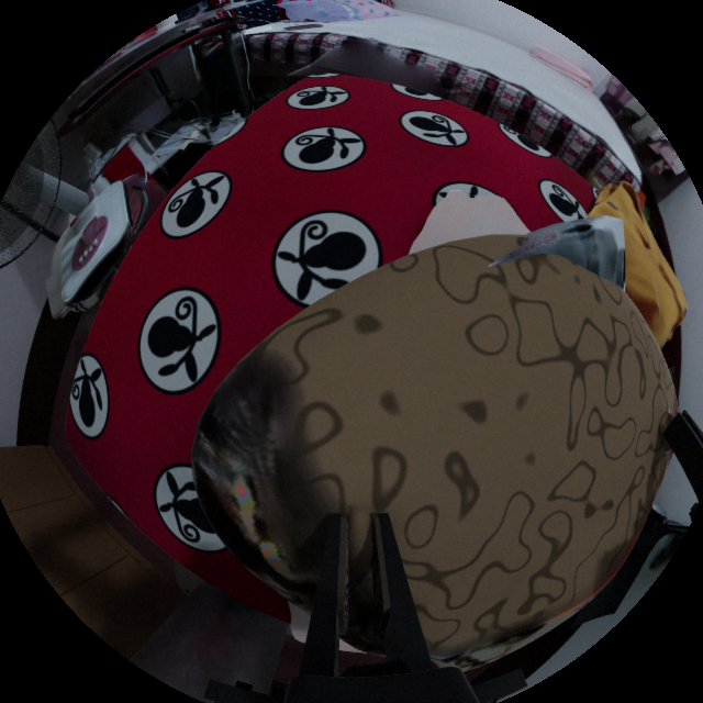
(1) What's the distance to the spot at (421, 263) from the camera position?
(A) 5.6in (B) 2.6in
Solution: (A)
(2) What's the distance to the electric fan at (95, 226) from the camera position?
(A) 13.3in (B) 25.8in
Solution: (A)
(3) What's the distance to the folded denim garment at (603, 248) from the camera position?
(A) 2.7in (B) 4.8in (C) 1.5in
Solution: (B)
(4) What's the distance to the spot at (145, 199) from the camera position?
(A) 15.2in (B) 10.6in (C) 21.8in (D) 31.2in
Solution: (A)
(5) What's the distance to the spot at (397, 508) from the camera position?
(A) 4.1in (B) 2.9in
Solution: (A)
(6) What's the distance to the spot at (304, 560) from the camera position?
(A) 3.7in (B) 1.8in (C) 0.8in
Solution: (A)
